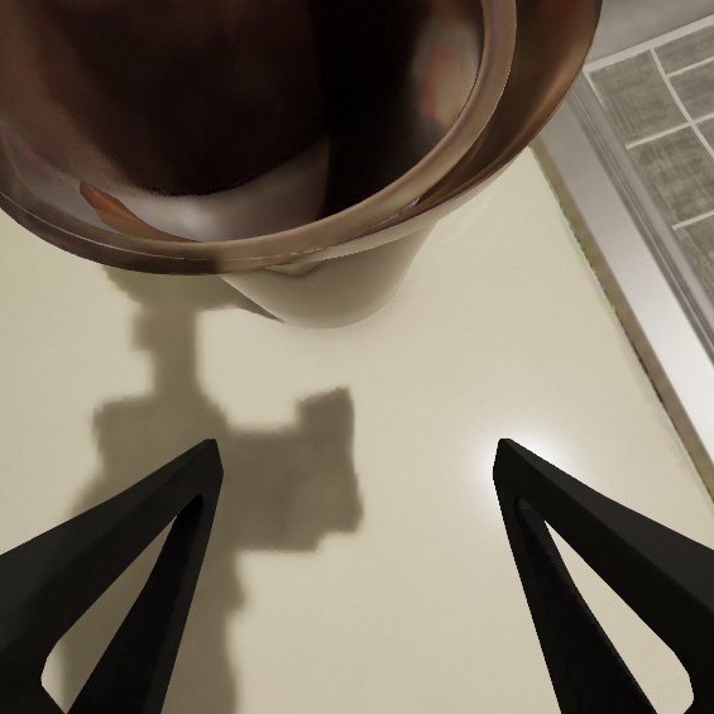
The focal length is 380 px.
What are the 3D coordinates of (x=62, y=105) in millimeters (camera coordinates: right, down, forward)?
(-84, -72, 101)

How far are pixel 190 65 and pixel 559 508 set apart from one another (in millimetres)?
180

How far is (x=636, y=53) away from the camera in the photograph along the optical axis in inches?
14.36

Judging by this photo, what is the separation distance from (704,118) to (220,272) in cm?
49.0

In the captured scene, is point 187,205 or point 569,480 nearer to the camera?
point 569,480

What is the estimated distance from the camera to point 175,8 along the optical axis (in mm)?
117

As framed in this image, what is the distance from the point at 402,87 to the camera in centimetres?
14.7

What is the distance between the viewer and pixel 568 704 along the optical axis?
79 mm

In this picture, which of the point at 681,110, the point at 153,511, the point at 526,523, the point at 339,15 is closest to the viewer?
the point at 153,511

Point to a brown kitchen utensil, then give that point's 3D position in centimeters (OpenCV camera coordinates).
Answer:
(279,28), at (-3.0, -12.5, 13.9)

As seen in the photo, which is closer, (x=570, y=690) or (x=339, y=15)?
(x=570, y=690)

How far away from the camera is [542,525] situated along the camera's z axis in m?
0.096

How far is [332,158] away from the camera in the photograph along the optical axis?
0.184 metres

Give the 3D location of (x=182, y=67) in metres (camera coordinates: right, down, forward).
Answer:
(-0.065, -0.106, 0.132)

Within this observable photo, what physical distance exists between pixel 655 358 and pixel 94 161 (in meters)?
0.271

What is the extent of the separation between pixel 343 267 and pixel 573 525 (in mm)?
87

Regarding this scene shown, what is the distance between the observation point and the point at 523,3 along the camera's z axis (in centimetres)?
10.3

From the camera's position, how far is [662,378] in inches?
8.52
